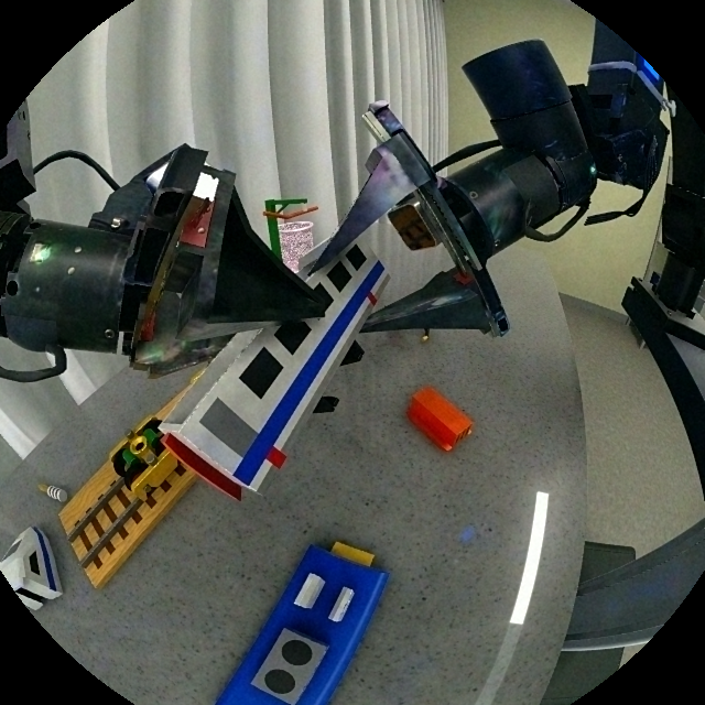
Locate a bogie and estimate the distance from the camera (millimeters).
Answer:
(131, 447), 192 millimeters

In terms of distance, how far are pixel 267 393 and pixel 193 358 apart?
0.077 meters

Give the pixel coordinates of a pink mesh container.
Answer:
(295, 271)

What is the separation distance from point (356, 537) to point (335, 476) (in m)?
0.058

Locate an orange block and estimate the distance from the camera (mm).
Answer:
(438,424), 246 mm

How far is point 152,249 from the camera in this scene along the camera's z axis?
0.080 metres

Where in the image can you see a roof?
(321, 609)

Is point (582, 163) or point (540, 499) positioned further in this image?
point (540, 499)

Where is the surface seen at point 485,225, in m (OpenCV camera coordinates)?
(0.070, -0.067, 0.130)

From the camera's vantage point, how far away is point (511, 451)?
0.234 m

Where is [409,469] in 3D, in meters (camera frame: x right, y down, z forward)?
(0.049, 0.102, 0.231)

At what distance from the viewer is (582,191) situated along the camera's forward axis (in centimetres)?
11.7

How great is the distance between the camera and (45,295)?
6.1 cm

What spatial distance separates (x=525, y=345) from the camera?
1.194ft

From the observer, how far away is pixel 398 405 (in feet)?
0.954

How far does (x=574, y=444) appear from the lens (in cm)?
22.6

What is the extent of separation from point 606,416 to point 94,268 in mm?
1891

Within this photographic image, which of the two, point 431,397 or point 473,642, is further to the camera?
point 431,397

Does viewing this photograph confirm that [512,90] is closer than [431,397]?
Yes

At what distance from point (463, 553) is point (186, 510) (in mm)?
231

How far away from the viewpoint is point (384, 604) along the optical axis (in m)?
0.141
